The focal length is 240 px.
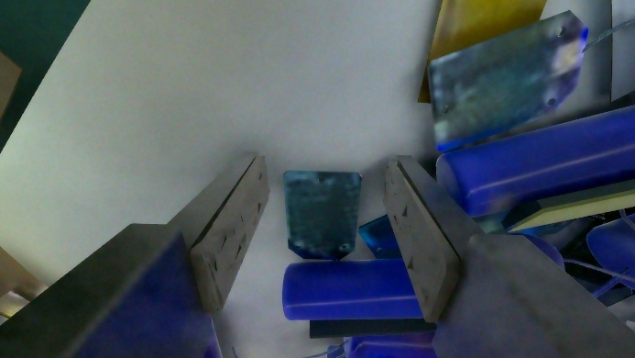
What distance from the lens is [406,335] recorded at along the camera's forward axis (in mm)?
87

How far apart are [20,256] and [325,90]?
5.63 inches

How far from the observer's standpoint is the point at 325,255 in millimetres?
91

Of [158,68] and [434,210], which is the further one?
[158,68]

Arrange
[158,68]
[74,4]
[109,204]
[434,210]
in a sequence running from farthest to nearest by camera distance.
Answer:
[74,4]
[109,204]
[158,68]
[434,210]

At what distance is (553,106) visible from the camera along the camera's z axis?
0.061 metres

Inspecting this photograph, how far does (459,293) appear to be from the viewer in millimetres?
35

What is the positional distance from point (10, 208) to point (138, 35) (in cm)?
8.8

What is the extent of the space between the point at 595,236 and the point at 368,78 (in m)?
0.080

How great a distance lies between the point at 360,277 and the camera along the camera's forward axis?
7.8cm

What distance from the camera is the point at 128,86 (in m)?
0.069

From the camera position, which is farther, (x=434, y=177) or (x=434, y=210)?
(x=434, y=177)

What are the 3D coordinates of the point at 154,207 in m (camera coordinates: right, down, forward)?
(-0.058, 0.010, 0.089)

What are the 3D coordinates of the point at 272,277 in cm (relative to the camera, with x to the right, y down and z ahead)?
(-1.9, 4.1, 10.3)

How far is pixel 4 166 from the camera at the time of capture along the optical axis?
84 mm

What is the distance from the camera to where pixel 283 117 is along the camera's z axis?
2.77 inches
